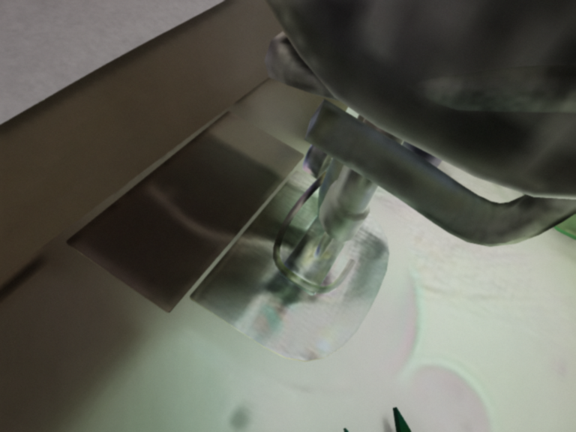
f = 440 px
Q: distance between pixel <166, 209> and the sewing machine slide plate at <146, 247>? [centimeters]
1.5 centimeters
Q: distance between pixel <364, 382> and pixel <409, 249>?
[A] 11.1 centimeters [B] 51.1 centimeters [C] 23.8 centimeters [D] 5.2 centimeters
D
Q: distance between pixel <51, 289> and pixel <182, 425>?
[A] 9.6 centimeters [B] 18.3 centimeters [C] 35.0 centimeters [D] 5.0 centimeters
D
